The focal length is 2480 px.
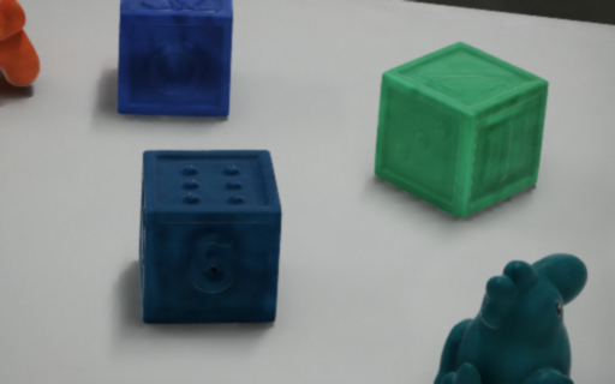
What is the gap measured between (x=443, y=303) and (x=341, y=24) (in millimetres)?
277

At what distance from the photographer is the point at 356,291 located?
1051 mm

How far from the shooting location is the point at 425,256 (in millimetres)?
1080

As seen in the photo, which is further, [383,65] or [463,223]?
[383,65]

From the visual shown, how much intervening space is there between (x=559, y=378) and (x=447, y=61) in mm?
233

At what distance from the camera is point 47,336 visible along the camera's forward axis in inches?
39.62

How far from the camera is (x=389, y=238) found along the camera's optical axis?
3.584 ft

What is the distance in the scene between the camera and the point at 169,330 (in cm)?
101.6

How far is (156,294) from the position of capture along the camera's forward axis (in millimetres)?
1011

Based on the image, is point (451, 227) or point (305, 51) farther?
point (305, 51)

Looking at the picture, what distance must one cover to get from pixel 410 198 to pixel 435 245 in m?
0.043

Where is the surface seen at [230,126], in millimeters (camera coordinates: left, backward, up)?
(37, -1178, 31)

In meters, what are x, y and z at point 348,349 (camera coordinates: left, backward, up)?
(-0.017, -1.010, -0.064)

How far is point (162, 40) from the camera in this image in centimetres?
116.4

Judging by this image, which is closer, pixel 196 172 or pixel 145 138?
pixel 196 172

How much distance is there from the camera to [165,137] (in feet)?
3.820

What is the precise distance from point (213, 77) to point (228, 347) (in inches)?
8.07
